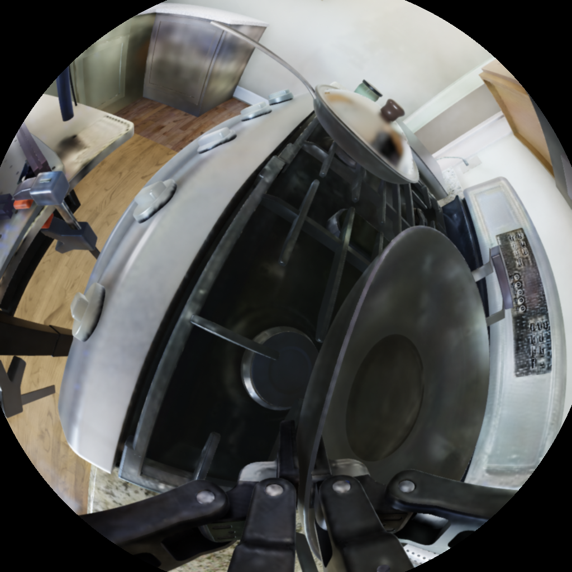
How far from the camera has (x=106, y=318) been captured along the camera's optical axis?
12.1 cm

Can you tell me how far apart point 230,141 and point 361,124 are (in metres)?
0.197

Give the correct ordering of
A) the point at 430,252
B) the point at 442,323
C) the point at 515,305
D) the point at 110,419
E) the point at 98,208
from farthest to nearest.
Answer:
the point at 98,208 → the point at 515,305 → the point at 442,323 → the point at 430,252 → the point at 110,419

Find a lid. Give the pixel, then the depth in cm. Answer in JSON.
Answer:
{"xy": [348, 104], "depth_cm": 24.4}

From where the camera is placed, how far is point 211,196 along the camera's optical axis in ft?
0.600

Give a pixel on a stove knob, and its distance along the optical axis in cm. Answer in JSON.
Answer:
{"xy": [90, 305], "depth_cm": 11.4}

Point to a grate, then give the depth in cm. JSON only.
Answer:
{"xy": [148, 471], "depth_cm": 9.8}

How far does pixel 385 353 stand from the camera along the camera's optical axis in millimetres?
161

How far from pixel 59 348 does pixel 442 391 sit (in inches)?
31.42

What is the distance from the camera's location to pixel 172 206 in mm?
164

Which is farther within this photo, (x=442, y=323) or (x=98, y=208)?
(x=98, y=208)

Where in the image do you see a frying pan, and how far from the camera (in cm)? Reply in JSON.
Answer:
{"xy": [329, 119], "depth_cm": 24.9}

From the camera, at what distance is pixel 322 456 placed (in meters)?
0.056

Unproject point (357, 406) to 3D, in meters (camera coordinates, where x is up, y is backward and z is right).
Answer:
(-0.091, -0.136, 0.053)

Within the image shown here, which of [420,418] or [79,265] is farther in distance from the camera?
[79,265]

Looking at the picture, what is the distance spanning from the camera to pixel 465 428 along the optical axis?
148mm

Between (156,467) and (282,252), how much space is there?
22.2 cm

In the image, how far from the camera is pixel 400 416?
6.14 inches

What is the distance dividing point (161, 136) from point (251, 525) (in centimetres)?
185.6

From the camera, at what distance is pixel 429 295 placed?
18.5cm

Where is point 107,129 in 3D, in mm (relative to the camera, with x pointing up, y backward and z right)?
(255, -191, -290)
